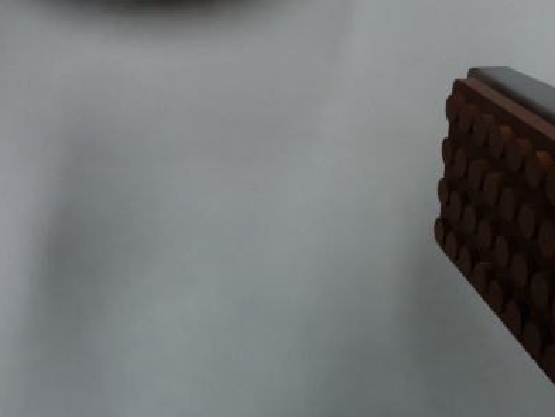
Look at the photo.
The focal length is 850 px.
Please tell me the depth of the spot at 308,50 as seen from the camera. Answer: 19.0 centimetres.
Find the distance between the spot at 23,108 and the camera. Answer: 17.9 centimetres.
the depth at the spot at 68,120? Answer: 18.0 centimetres.
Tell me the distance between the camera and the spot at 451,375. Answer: 18.7 centimetres.
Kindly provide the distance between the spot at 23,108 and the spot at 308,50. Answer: 6.4 centimetres.
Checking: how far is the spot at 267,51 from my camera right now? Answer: 18.8 centimetres.
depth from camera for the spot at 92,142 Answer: 18.0 centimetres.
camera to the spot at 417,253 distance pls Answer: 18.8 centimetres.
